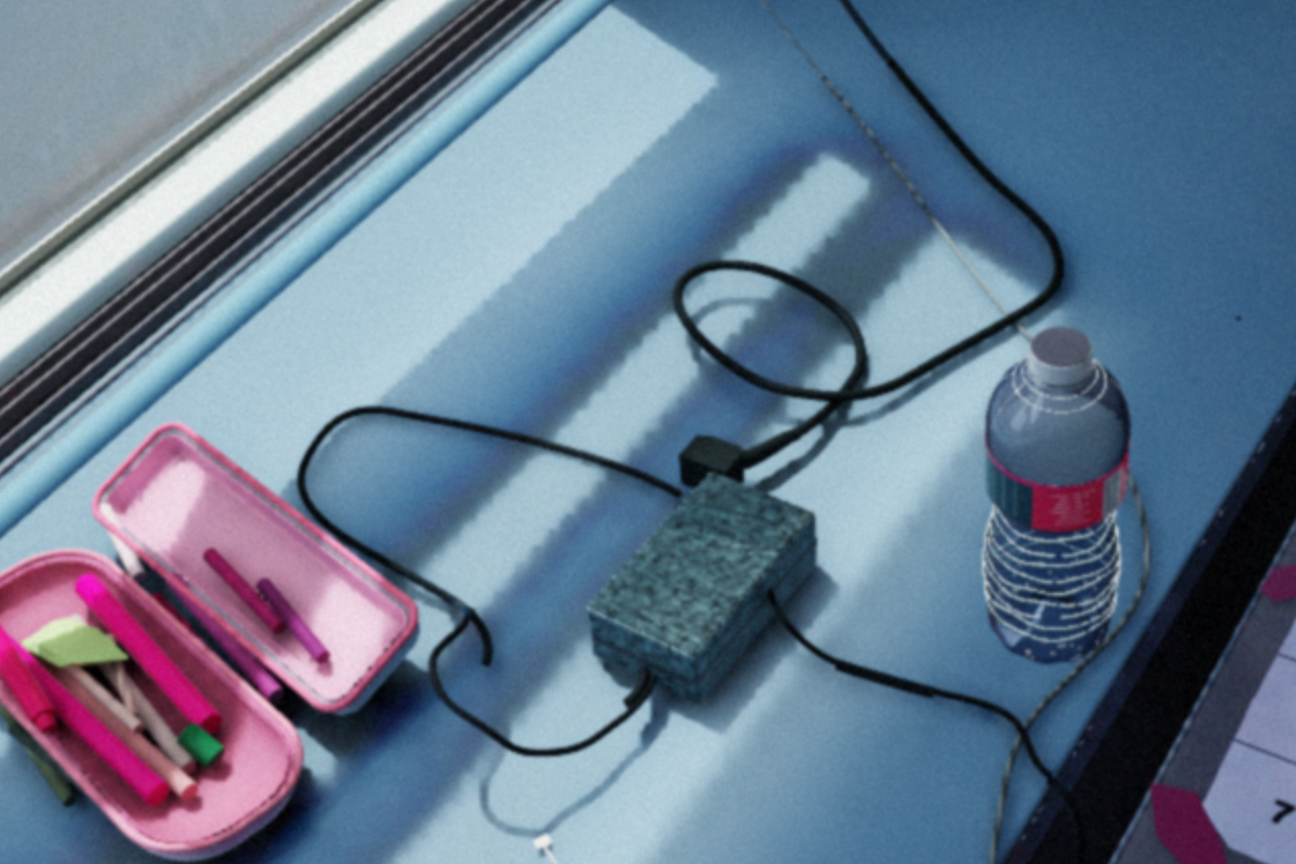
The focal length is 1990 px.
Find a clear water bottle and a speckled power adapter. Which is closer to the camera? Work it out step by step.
Clear water bottle: at (1042, 504), depth: about 91.1 cm
Speckled power adapter: at (714, 573), depth: about 101.9 cm
Compare the depths: 91.1 < 101.9
Closer to the camera: clear water bottle
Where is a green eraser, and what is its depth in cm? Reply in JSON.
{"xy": [70, 634], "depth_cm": 105.9}
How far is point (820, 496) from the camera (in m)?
1.109
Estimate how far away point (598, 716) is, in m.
1.006
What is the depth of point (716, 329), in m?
1.231
